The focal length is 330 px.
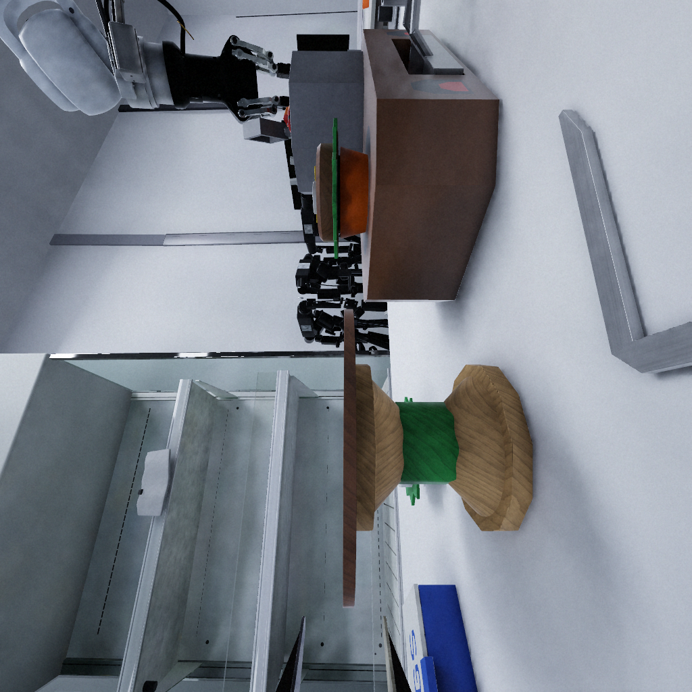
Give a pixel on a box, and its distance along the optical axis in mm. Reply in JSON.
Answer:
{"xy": [445, 669], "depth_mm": 227}

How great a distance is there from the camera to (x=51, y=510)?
3.405 ft

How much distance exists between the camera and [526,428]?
16.0 centimetres

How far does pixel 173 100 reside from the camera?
42.5cm

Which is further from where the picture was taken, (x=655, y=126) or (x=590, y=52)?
(x=590, y=52)

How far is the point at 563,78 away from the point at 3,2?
21.84 inches

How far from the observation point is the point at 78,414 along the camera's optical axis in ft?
3.746

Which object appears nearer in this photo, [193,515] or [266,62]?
[266,62]

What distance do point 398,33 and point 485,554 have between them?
0.473 metres

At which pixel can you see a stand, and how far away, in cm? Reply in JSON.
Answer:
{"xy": [432, 438], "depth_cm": 18.2}

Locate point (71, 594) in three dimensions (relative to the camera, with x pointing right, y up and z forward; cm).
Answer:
(-93.6, -84.6, 111.6)

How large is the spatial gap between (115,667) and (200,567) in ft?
1.180

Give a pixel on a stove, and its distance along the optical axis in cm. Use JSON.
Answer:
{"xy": [401, 182], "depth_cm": 19.5}

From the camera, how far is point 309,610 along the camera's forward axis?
44.17 inches

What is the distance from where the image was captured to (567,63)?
0.134m

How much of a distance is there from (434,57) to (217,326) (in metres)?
1.838

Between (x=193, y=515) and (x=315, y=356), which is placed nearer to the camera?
(x=315, y=356)

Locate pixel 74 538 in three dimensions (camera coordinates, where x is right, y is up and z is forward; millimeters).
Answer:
(-936, -663, 1129)

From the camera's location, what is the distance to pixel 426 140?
0.193 metres

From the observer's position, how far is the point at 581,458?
4.94 inches
